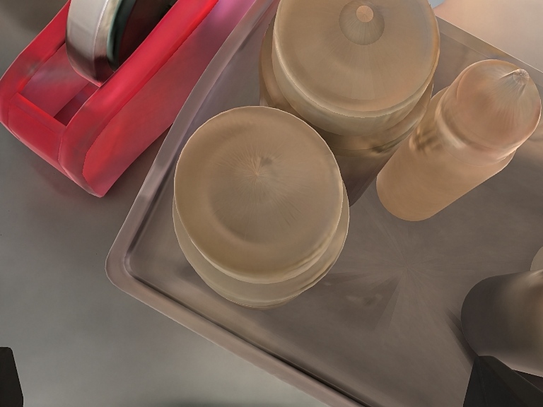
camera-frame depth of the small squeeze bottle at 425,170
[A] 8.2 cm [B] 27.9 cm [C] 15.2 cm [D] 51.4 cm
[B] 27.9 cm
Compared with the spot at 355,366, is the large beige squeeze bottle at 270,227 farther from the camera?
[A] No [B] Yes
[A] No
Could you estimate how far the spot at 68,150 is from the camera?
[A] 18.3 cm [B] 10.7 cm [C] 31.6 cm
[C] 31.6 cm
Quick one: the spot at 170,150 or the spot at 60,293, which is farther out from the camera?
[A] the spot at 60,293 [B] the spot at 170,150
[A] the spot at 60,293
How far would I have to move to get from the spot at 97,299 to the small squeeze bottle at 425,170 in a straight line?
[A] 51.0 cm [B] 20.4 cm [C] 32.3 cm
[B] 20.4 cm
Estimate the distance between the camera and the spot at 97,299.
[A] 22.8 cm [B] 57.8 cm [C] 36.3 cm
[C] 36.3 cm
